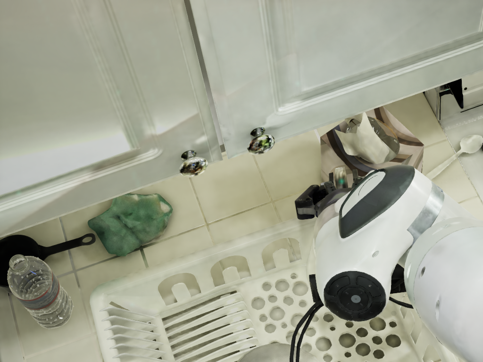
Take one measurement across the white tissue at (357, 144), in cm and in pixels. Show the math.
Real size: about 5.0 cm
Edges: (345, 152), (375, 133)
Size in pixels = sqrt((375 - 345)^2 + (152 - 133)^2) = 36 px
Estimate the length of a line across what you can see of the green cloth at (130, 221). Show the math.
Real size: about 12.2 cm
Edges: (101, 243), (163, 198)
Size in pixels = sqrt((163 - 101)^2 + (243 - 198)^2) = 77 px
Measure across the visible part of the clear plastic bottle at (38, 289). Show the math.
Real size: about 6.2 cm
Edges: (21, 303), (56, 276)
Size in pixels = sqrt((56 - 21)^2 + (303 - 276)^2) = 44 px
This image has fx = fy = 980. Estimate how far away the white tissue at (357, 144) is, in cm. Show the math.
Depth = focal length * real size / size in pixels = 980 * 5.0 / 36 = 136.1 cm
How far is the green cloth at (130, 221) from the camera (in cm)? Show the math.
Depth = focal length * real size / size in pixels = 980 * 12.2 / 77 = 155.3 cm
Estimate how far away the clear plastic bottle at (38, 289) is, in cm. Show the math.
Depth = focal length * real size / size in pixels = 980 * 6.2 / 44 = 138.1 cm
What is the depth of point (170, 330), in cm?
147.3
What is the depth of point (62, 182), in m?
1.01
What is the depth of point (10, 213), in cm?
101.7
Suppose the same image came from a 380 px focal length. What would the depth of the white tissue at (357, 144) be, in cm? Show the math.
Depth = focal length * real size / size in pixels = 380 * 5.0 / 36 = 52.8 cm
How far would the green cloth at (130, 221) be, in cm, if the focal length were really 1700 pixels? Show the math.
Depth = focal length * real size / size in pixels = 1700 * 12.2 / 77 = 269.4 cm
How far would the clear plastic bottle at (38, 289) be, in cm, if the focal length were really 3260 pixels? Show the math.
Depth = focal length * real size / size in pixels = 3260 * 6.2 / 44 = 459.4 cm
